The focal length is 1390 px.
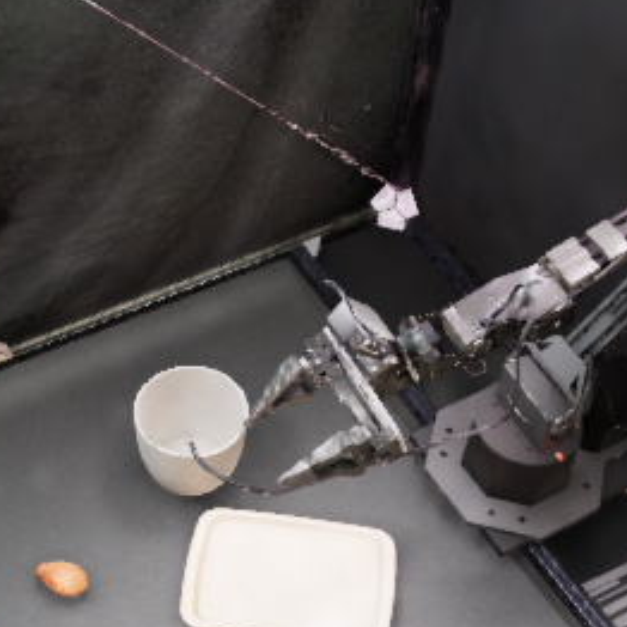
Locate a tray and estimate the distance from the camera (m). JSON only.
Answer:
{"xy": [264, 561], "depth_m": 1.516}

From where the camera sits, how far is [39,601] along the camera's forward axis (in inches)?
57.75

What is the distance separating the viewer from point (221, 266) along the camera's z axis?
5.815 feet

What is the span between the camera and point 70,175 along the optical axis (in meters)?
1.53

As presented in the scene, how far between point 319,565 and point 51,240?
0.47m

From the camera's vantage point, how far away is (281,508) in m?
1.56

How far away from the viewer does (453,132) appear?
172.8cm

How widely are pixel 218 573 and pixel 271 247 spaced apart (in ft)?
1.56

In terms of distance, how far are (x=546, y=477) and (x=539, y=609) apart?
145 millimetres

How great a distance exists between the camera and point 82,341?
1.69 m

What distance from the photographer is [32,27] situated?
1364 mm

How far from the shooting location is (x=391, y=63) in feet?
5.55

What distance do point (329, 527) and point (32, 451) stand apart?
0.35 metres

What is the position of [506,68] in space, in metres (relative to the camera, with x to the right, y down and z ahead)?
(0.217, -0.276, 1.570)

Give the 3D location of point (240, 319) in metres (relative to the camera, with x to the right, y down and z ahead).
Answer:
(-0.091, 0.008, 1.742)
